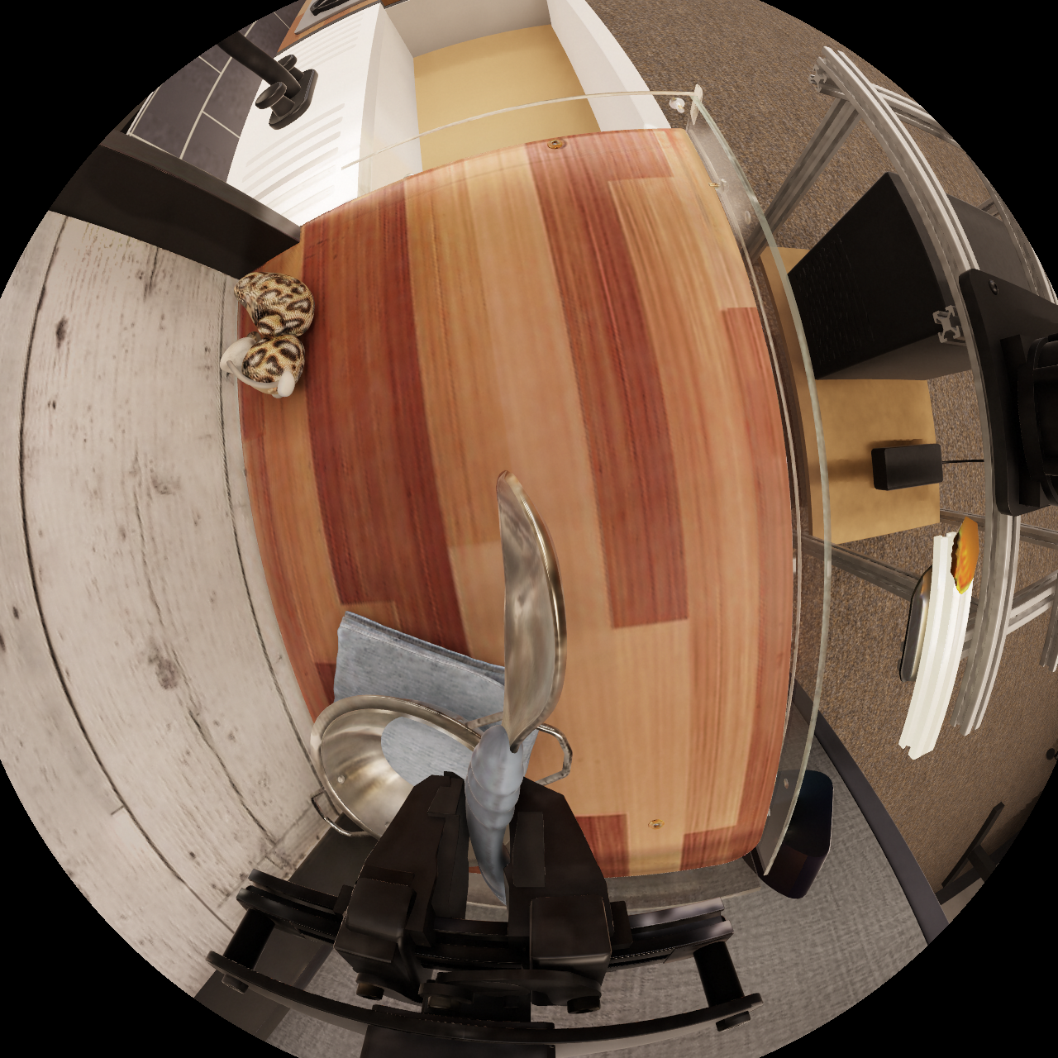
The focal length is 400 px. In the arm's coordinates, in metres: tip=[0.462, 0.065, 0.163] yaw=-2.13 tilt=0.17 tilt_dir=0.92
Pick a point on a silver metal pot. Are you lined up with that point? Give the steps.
Silver metal pot: at (333, 746)
Where the gripper would land: (529, 688)
Offset right in the picture ≈ -0.085 m
Offset up in the picture ≈ -0.033 m
Picture right, in the arm's axes = (cos(yaw), sin(yaw)) = (cos(-2.13), sin(-2.13)) = (-0.531, -0.848)
Picture up, in the arm's axes = (-sin(yaw), cos(yaw)) = (0.848, -0.531)
Move = offset right × picture right + offset up × picture up = -0.085 × (-0.531, -0.848) + (-0.033) × (0.848, -0.531) = (0.017, 0.090) m
Goal = tip + move = (0.462, 0.065) + (0.017, 0.090) = (0.479, 0.155) m
Distance to move = √(0.017² + 0.090²) = 0.092 m
Lined up (within 0.02 m)? 0.092 ≥ 0.02, so no
